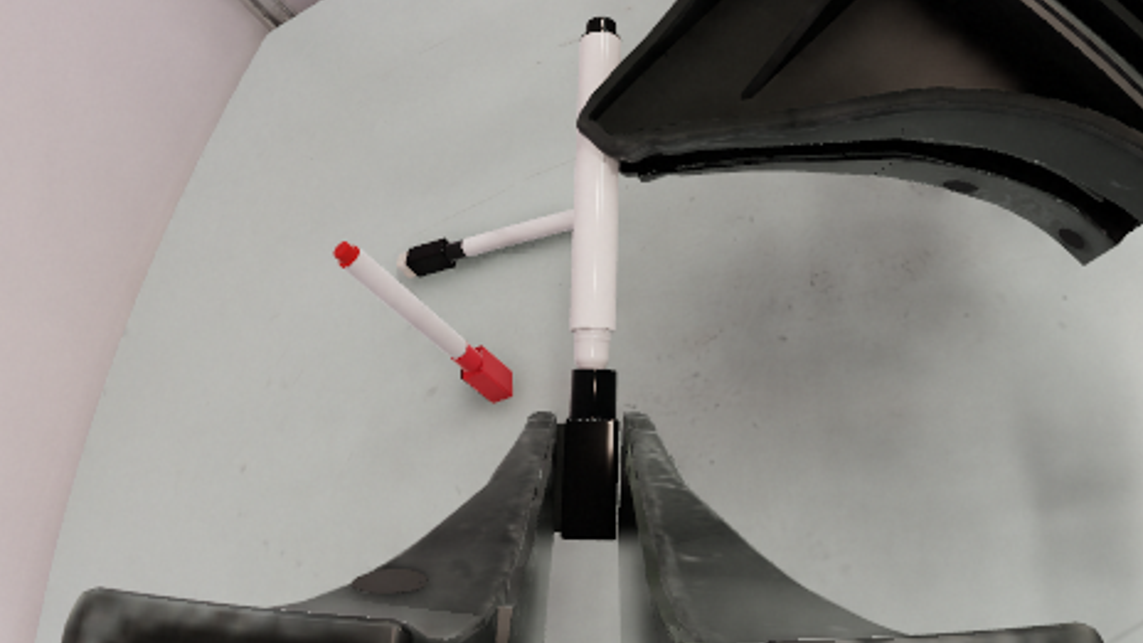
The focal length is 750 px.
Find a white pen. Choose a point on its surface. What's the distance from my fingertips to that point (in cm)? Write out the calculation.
Where the fingertips would meet: at (590, 398), depth ≈ 14.3 cm
White pen: at (592, 250), depth ≈ 14.5 cm
Forward = object depth - fingertip depth = 14.5 - 14.3 = 0.2 cm
Right of the fingertips ≈ 0.0 cm
Down from the fingertips ≈ -2.9 cm
Total distance = √(forward² + right² + down²) = √(0.2² + 0.0² + (-2.9)²) = 2.9 cm
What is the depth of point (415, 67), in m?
0.501
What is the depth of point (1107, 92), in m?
0.102
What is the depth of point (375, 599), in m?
0.066
